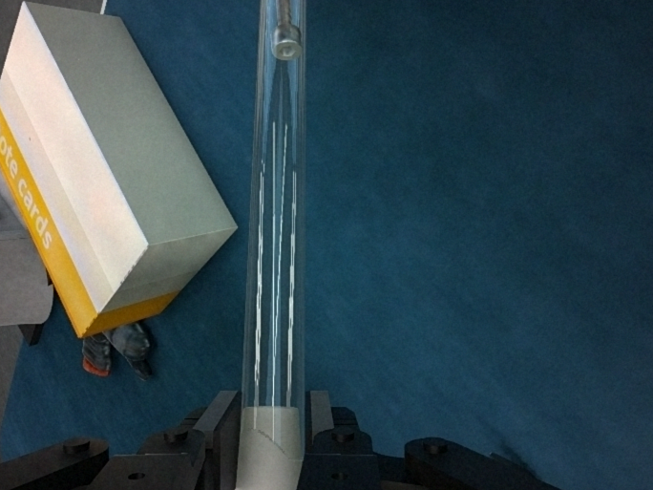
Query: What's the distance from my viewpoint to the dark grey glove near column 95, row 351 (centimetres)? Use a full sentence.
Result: The estimated depth of the dark grey glove near column 95, row 351 from the camera is 47.5cm.
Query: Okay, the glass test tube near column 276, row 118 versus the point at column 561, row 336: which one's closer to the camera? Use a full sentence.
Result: The nearer to the camera, of the glass test tube near column 276, row 118 and the point at column 561, row 336, is the glass test tube near column 276, row 118.
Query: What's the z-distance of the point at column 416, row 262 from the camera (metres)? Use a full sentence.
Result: In this image, the depth of the point at column 416, row 262 is roughly 0.263m.
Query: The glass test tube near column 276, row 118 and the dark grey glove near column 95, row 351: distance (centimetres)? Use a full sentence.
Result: The actual distance between the glass test tube near column 276, row 118 and the dark grey glove near column 95, row 351 is close to 39.3cm.
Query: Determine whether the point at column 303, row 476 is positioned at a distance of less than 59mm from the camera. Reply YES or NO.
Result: NO
